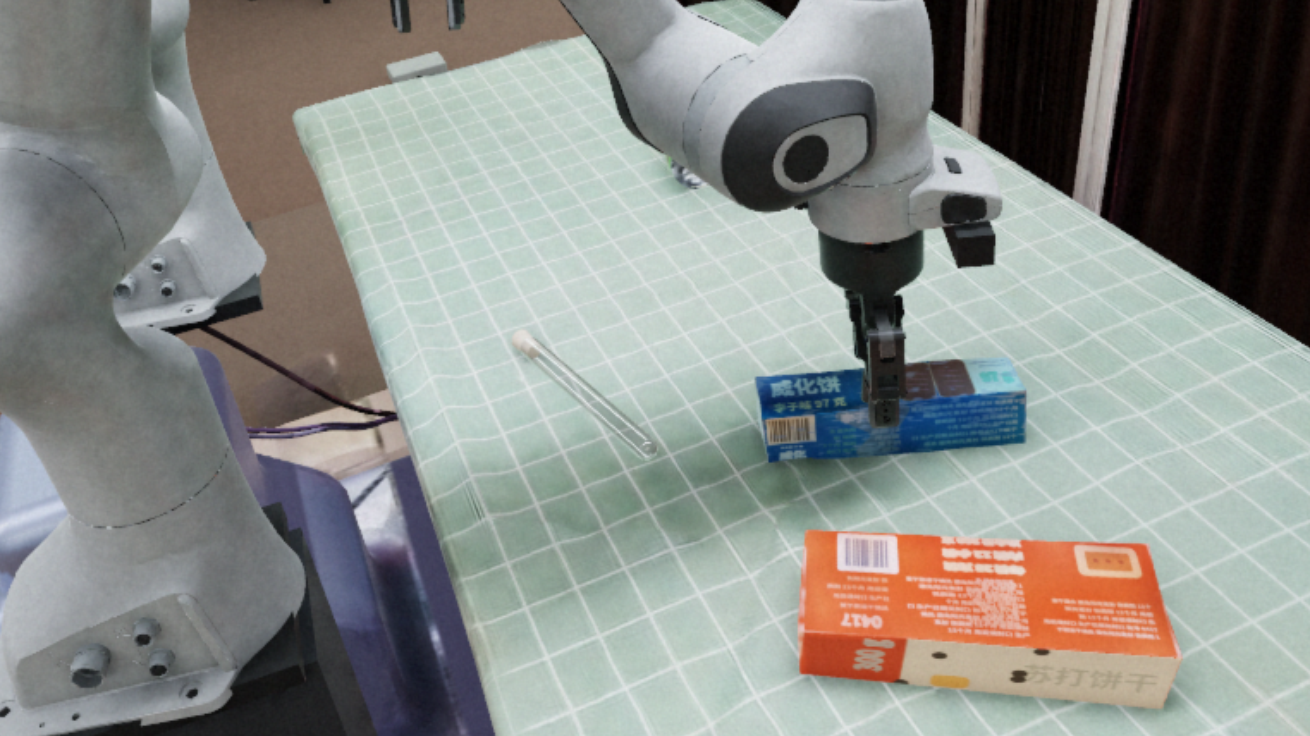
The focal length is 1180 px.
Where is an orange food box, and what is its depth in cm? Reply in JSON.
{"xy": [1015, 642], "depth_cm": 71.4}
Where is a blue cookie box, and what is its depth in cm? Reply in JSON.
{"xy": [934, 420], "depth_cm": 91.3}
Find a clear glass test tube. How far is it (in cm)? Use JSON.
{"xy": [587, 398], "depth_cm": 100.9}
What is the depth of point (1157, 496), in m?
0.849
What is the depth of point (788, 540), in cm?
86.1
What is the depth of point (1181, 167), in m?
1.361
